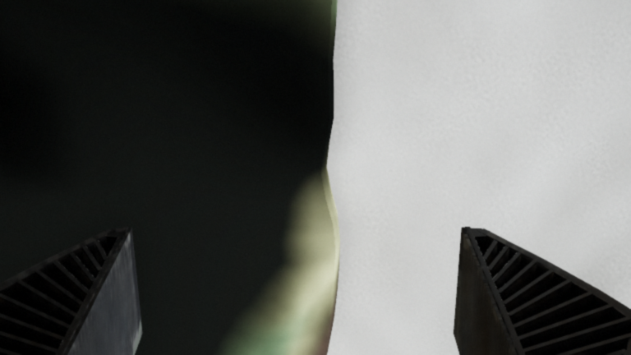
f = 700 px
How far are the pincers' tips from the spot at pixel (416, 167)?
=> 4.7 centimetres
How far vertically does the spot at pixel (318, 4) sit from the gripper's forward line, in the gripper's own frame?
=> up: 5.0 centimetres
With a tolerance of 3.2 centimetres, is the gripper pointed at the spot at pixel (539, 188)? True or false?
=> false
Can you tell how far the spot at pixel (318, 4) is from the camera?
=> 16.0 centimetres
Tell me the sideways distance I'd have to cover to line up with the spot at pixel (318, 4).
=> right: 0.4 centimetres
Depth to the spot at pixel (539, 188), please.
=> 18.8 centimetres
